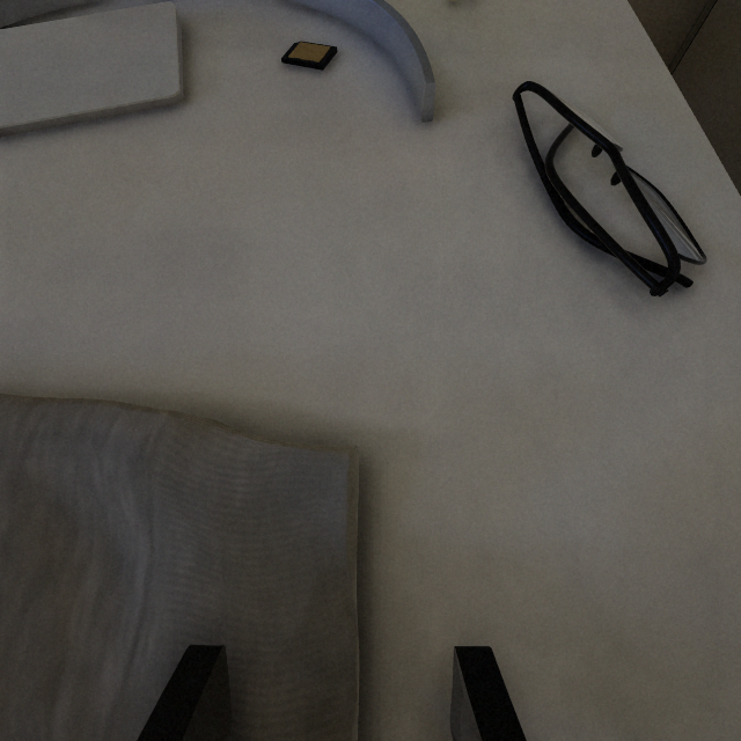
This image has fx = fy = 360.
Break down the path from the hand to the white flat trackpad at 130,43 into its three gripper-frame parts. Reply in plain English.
I can touch the white flat trackpad at 130,43 with my fingertips by moving 163 millimetres to the left, 267 millimetres up and 222 millimetres forward.
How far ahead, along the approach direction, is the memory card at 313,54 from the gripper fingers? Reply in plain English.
Only counting the approach direction, the memory card at 313,54 is forward of the fingertip plane by 213 millimetres.
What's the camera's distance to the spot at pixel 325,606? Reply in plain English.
The z-distance from the camera to the spot at pixel 325,606 is 104 millimetres.
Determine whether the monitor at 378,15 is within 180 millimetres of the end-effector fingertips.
Nope.
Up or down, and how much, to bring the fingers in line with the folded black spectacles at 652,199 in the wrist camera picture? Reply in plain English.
To line the gripper up with the folded black spectacles at 652,199 in its own frame, it must move 130 millimetres up.
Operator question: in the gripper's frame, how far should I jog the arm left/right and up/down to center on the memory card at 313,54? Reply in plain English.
The alignment correction needed for the memory card at 313,54 in the gripper's own frame is 33 millimetres to the left and 254 millimetres up.
